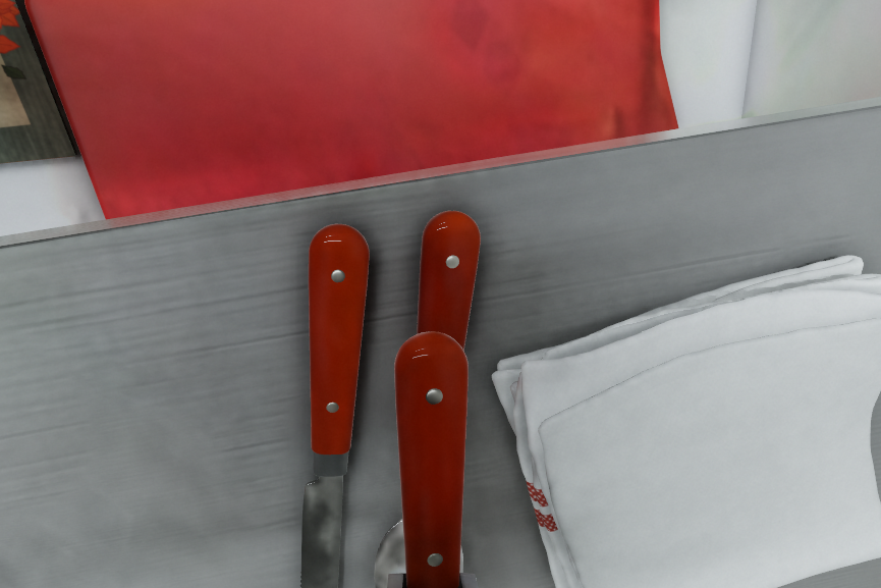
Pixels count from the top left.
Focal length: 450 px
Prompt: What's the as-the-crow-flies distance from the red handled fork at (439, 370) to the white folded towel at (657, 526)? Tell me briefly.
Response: About 136 mm, straight-line.

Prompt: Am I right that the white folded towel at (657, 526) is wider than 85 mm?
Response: Yep.

